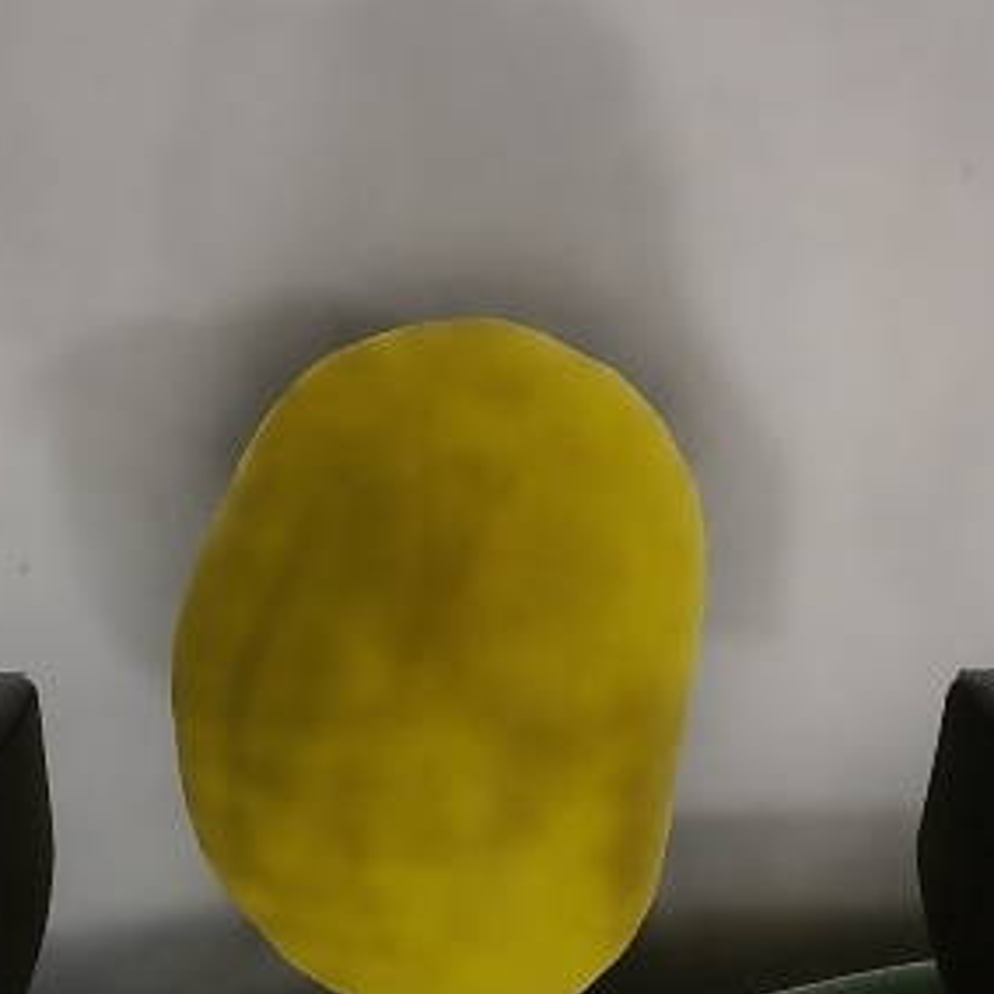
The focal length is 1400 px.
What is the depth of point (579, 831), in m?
0.108
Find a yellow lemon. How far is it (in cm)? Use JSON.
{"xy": [355, 701], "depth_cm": 10.6}
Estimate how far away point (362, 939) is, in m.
0.115
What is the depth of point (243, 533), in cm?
11.5
